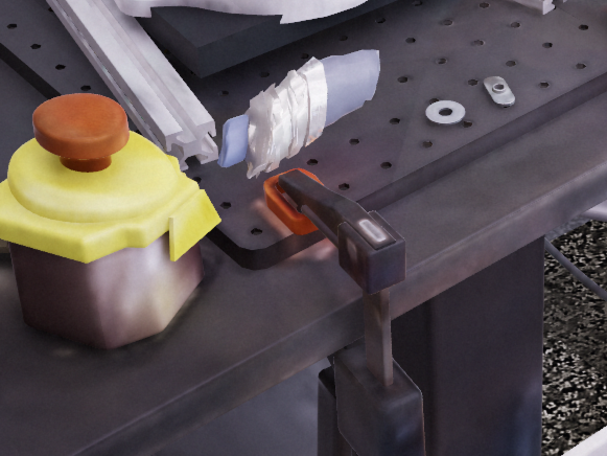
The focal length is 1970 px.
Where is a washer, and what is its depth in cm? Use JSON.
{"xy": [449, 106], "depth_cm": 97.7}
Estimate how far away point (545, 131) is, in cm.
98.3
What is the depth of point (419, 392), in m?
0.899
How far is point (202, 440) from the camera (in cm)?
170.3
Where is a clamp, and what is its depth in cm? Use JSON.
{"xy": [358, 415], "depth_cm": 91.6}
